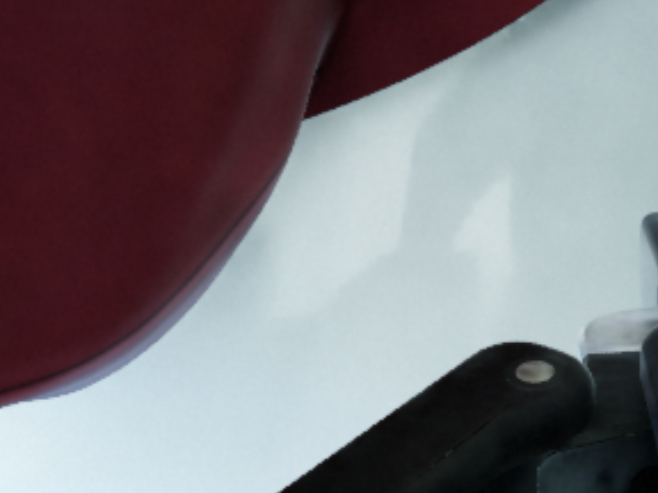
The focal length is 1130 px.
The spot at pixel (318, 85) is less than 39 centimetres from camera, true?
Yes
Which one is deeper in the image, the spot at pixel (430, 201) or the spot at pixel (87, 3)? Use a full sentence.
Comparing how far the spot at pixel (87, 3) and the spot at pixel (430, 201) are from the camera, the farther is the spot at pixel (430, 201).
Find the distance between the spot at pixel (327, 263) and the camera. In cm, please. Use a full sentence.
In camera coordinates, the spot at pixel (327, 263) has a depth of 26.4 centimetres.
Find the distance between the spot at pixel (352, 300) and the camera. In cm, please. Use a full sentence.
The spot at pixel (352, 300) appears at a camera distance of 26.9 centimetres.
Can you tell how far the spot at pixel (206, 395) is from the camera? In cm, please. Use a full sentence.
Judging by eye, the spot at pixel (206, 395) is 29.3 centimetres from the camera.
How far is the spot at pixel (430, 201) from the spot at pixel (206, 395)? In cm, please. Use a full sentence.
The real-world distance between the spot at pixel (430, 201) and the spot at pixel (206, 395) is approximately 8.3 centimetres.
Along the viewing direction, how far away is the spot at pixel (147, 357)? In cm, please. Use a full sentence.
The distance between the camera and the spot at pixel (147, 357) comes out to 28.8 centimetres.
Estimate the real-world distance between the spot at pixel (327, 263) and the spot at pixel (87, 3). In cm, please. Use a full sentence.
The actual distance between the spot at pixel (327, 263) and the spot at pixel (87, 3) is close to 11.1 centimetres.
